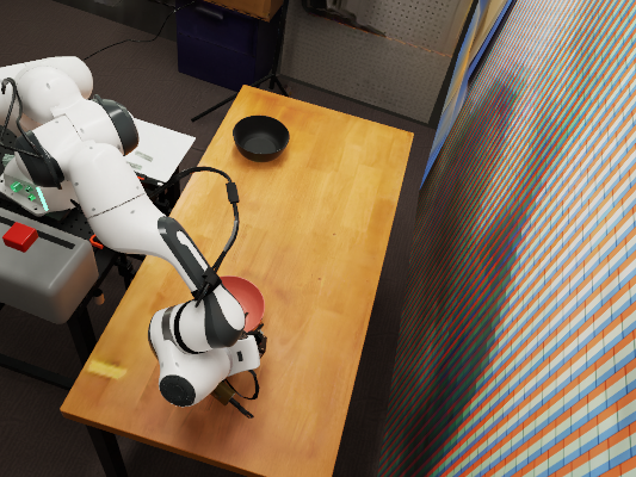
What's the depth to the black bowl seen at (254, 135)? (in feet) -> About 6.2 ft.
In terms of depth, which comes first from the camera: the surface at (350, 180) or the surface at (264, 330)? -> The surface at (264, 330).
dist the surface at (168, 276) to the black bowl seen at (254, 135)? (in feet) -> About 1.9 ft.
Is the surface at (407, 220) further away from the camera than the surface at (168, 276)? (Y/N) -> Y.
For the surface at (318, 437) and the surface at (34, 103), which is farther from the camera? -> The surface at (318, 437).
How far is the surface at (109, 382) from me, looking through this camera? (in feet) -> About 4.5 ft.
